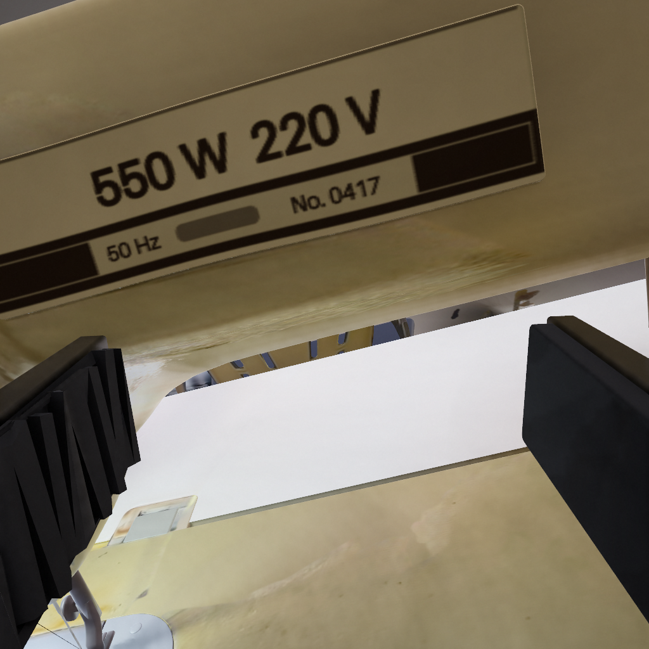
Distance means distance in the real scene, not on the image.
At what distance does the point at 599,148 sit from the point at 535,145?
15 mm

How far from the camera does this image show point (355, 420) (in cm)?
38.5

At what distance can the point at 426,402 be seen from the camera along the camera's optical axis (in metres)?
0.38

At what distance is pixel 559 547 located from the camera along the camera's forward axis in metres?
0.24

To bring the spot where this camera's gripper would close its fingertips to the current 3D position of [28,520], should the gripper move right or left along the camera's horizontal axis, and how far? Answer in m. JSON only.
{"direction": "left", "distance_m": 0.030}

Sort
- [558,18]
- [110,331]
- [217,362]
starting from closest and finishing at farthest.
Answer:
1. [558,18]
2. [110,331]
3. [217,362]

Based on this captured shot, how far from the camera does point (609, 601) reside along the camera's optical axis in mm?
207

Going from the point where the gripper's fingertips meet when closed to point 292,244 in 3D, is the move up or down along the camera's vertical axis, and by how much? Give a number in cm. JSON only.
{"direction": "up", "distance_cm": 3.0}

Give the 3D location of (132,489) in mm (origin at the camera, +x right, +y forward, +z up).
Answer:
(-136, 377, -117)

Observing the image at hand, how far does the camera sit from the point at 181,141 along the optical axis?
0.404 feet

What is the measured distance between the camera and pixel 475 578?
0.23 meters

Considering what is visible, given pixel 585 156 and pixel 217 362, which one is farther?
pixel 217 362

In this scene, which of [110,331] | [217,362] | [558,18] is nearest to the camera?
[558,18]

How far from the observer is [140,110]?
0.12m

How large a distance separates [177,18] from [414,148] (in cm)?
6.0

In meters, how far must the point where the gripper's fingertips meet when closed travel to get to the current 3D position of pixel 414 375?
0.35

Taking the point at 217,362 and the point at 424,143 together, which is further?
the point at 217,362

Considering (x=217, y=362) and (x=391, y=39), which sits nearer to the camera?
(x=391, y=39)

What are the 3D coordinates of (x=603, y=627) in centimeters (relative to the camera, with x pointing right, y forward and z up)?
(10.5, 19.9, -11.4)

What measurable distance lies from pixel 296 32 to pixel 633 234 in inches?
3.74

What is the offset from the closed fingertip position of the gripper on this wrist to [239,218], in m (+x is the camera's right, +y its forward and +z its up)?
(-0.021, 0.047, 0.036)

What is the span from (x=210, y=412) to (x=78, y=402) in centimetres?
40.6

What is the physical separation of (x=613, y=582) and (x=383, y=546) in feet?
0.33

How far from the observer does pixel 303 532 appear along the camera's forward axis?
0.29m

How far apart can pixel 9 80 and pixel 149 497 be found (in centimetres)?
30.1

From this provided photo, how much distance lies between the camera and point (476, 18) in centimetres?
11.5

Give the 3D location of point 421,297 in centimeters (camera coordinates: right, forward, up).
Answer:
(2.6, 14.2, 0.7)
